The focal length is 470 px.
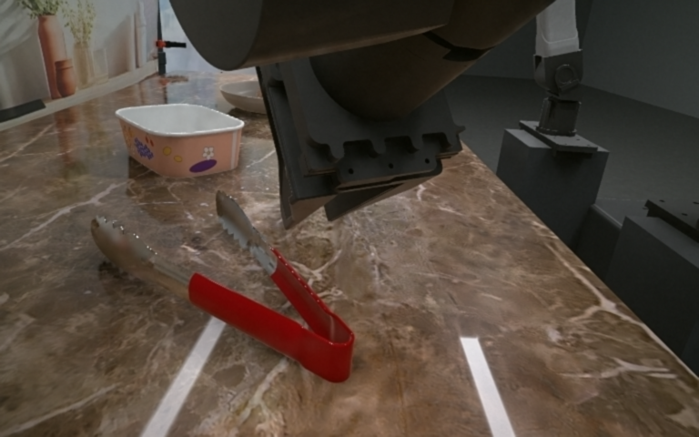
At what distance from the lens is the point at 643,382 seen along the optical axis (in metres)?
0.277

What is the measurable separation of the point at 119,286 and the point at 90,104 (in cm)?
70.5

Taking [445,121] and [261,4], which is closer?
[261,4]

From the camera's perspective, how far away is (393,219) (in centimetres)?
47.7

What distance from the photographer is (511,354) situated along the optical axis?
293 mm

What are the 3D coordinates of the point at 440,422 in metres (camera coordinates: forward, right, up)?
(0.240, 0.046, -0.103)

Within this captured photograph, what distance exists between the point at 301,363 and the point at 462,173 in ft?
1.431

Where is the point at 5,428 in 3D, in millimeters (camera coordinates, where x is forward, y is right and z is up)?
(220, -160, -97)

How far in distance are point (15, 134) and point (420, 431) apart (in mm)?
713

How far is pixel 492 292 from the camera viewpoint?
0.359m

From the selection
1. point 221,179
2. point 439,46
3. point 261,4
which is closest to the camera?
point 261,4

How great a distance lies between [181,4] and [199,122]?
0.598 m

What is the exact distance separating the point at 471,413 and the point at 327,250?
0.635ft

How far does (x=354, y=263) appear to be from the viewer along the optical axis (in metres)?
0.388

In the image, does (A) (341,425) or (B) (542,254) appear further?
(B) (542,254)

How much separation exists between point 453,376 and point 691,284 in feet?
0.984

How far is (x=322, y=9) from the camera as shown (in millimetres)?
86

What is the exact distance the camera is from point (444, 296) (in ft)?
1.149

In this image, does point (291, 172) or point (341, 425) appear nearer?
point (291, 172)

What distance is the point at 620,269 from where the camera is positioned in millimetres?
540

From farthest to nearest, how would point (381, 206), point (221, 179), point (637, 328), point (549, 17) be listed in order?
1. point (549, 17)
2. point (221, 179)
3. point (381, 206)
4. point (637, 328)

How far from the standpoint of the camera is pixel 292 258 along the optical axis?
0.389 metres

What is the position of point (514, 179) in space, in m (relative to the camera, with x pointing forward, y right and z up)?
(0.875, 0.305, 0.071)
